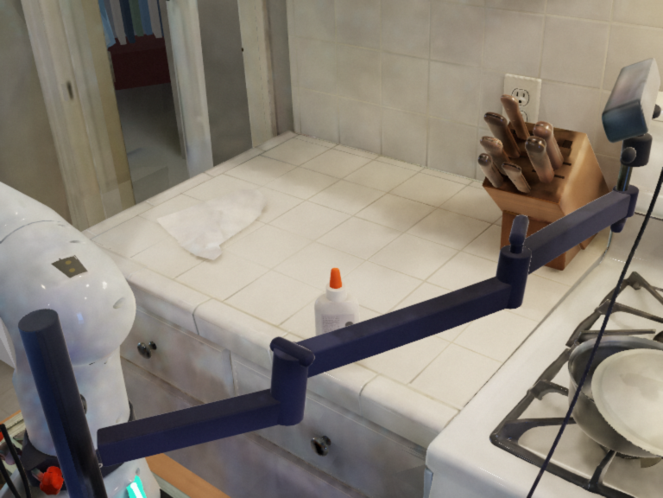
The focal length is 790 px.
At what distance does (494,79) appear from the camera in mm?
1408

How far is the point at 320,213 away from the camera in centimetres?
143.3

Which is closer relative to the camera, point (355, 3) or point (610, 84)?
point (610, 84)

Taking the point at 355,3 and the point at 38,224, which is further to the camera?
the point at 355,3

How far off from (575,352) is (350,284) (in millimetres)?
404

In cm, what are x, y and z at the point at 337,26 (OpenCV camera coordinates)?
(1.3, -44.4, 157.5)

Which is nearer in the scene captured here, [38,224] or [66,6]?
[38,224]

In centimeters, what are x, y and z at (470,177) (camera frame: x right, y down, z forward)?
(27.1, -13.8, 153.0)

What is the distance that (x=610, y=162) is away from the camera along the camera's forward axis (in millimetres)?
1338

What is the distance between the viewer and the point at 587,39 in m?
1.27

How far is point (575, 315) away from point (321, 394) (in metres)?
0.39

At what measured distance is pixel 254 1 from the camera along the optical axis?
168.7 cm

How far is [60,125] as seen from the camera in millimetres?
2361

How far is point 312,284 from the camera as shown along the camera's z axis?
1233 millimetres

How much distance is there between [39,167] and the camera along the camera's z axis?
7.950 ft

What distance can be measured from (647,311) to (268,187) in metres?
0.73

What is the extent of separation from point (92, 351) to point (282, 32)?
1.13m

